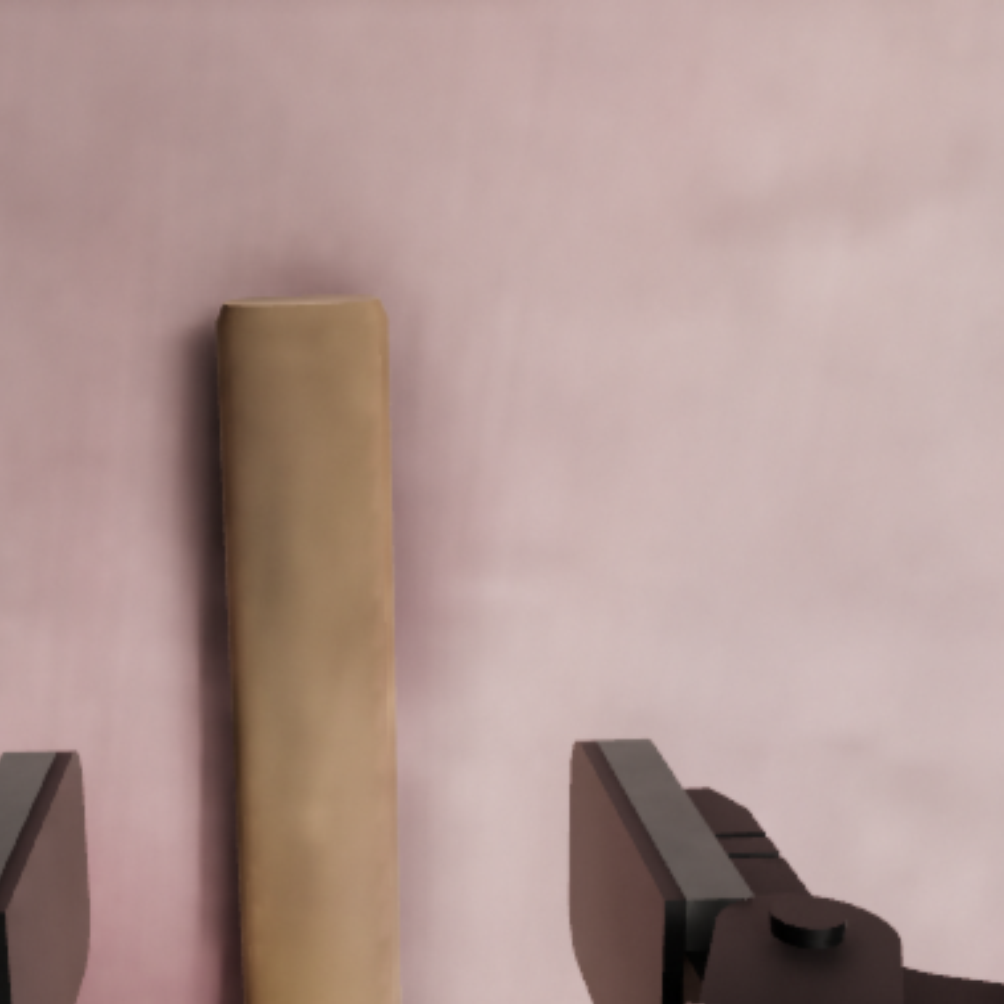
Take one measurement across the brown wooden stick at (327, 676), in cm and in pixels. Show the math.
Physical size ≈ 1.7 cm
Opposite edges: (230, 679), (394, 675)
Size in pixels = √((394 − 230)² + (679 − 675)²) = 164 px
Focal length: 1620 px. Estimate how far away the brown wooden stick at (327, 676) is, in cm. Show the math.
Distance = focal length × physical size ÷ size in pixels = 1620 × 1.7 ÷ 164 = 16.8 cm
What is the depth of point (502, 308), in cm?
17.4
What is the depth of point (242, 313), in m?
0.162
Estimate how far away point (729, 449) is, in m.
0.177
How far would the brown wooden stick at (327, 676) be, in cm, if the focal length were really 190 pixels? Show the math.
Distance = focal length × physical size ÷ size in pixels = 190 × 1.7 ÷ 164 = 2.0 cm
